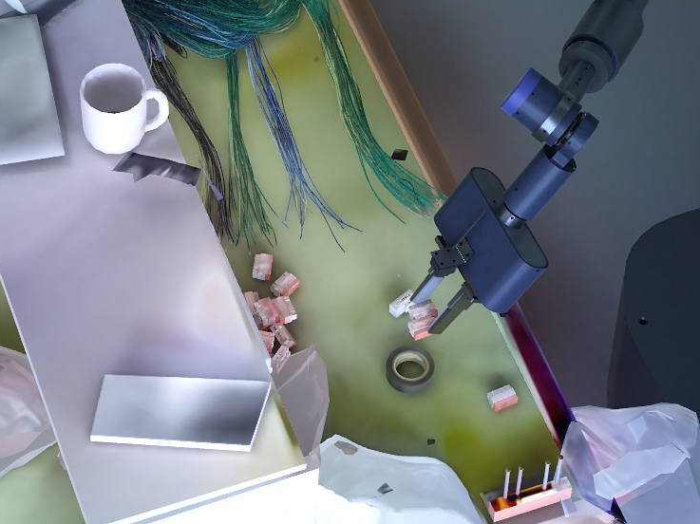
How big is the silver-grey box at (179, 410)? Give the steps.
Physical span ≈ 17.7 cm
Edges: (97, 405), (261, 416)
Apparent span = √((261 - 97)² + (416 - 405)²) = 164 px
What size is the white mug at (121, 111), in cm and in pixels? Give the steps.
Physical span ≈ 9.6 cm
Edges: (88, 73), (142, 136)
Apparent span = √((142 - 88)² + (136 - 73)²) = 83 px
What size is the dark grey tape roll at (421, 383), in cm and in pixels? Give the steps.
Physical span ≈ 5.8 cm
Edges: (385, 369), (433, 369)
Apparent span = 433 - 385 = 48 px
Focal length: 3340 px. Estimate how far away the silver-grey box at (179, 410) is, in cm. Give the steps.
Distance = focal length · physical span / apparent span = 3340 · 17.7 / 164 = 360.5 cm
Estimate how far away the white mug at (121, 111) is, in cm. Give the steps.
Distance = focal length · physical span / apparent span = 3340 · 9.6 / 83 = 386.3 cm
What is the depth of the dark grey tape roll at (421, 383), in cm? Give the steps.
Distance = focal length · physical span / apparent span = 3340 · 5.8 / 48 = 403.6 cm
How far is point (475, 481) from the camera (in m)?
3.96
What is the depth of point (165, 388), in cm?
359.7
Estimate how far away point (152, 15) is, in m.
4.30
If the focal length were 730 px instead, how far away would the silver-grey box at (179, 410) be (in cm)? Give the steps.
Distance = focal length · physical span / apparent span = 730 · 17.7 / 164 = 78.8 cm
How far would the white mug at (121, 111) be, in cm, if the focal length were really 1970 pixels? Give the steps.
Distance = focal length · physical span / apparent span = 1970 · 9.6 / 83 = 227.9 cm
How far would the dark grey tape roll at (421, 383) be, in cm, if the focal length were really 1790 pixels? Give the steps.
Distance = focal length · physical span / apparent span = 1790 · 5.8 / 48 = 216.3 cm
